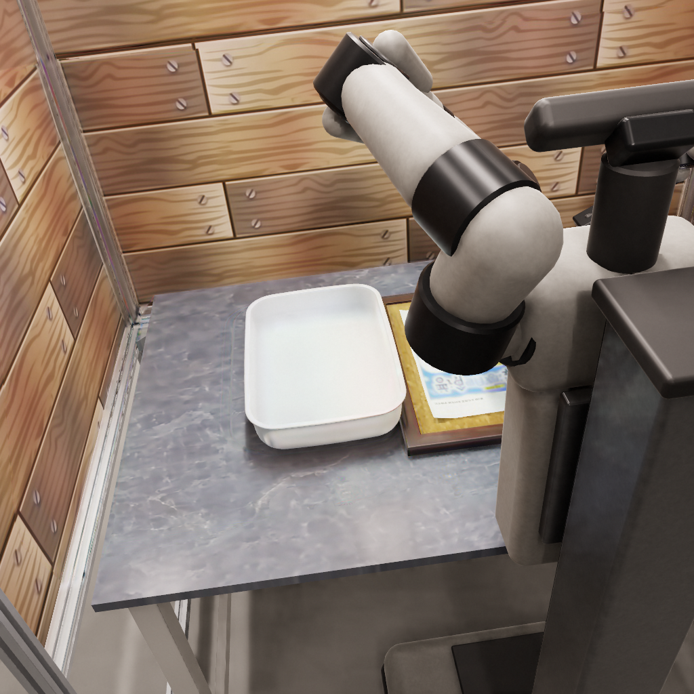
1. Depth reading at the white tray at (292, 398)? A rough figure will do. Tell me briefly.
Maybe 45 inches.
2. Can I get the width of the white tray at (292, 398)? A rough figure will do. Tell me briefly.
That'd be about 10 inches.
